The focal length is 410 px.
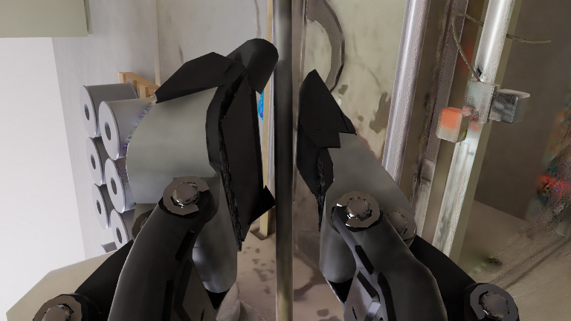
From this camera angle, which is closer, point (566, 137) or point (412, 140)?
point (412, 140)

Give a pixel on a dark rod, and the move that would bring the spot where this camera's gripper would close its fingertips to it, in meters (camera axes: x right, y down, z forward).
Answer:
(282,286), offset (-0.001, 0.061, -0.004)

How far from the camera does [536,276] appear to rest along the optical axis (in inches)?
28.52

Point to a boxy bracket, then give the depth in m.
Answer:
(482,95), 0.410 m

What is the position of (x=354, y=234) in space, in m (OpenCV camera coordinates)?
(0.014, 0.015, 0.082)

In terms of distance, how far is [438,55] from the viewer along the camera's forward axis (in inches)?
17.88

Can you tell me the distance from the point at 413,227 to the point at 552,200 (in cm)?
94.1

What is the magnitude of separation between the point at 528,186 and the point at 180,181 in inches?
38.76

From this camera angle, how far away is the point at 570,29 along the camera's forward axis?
30.72 inches

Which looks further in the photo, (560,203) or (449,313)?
(560,203)

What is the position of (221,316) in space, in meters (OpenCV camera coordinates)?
(-0.073, 0.180, 0.474)

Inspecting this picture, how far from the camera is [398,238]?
80 millimetres

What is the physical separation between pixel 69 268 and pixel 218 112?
2.338 ft

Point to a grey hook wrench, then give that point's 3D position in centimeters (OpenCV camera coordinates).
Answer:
(326, 12), at (5.7, -20.6, 57.1)

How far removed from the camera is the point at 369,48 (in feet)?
1.753

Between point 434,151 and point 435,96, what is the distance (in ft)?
0.216

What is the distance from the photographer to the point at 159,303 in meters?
0.066

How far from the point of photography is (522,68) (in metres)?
0.860

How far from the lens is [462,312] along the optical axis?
81mm

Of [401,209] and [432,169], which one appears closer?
[401,209]
